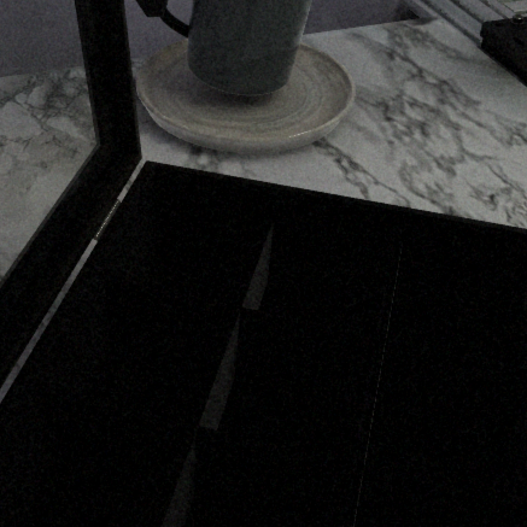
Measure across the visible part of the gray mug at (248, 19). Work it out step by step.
True size ≈ 9.1 cm
Edges: (191, 3), (302, 34)
Apparent size = sqrt((302 - 191)^2 + (34 - 3)^2) = 115 px
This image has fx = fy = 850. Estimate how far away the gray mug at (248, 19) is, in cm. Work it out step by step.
Distance from the camera = focal length * true size / apparent size = 850 * 9.1 / 115 = 67.3 cm
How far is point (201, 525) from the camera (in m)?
0.414
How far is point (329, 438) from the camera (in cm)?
45.5
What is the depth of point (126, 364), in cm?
49.2
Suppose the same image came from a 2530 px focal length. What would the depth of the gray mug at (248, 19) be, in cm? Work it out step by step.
Distance from the camera = focal length * true size / apparent size = 2530 * 9.1 / 115 = 200.2 cm
